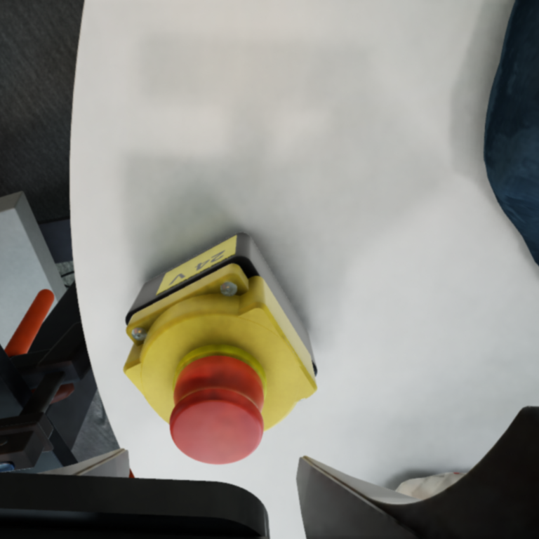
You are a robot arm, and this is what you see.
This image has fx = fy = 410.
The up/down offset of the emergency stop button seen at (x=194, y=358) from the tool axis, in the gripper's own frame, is 0.017 m up.
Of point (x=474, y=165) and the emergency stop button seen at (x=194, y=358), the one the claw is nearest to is the emergency stop button seen at (x=194, y=358).
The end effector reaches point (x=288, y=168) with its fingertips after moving 0.033 m to the right, 0.082 m up and 0.102 m forward.
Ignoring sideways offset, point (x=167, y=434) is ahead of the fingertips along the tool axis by 0.104 m.
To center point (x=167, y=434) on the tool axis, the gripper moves 0.038 m to the left and 0.099 m down.
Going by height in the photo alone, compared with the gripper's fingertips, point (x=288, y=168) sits higher.
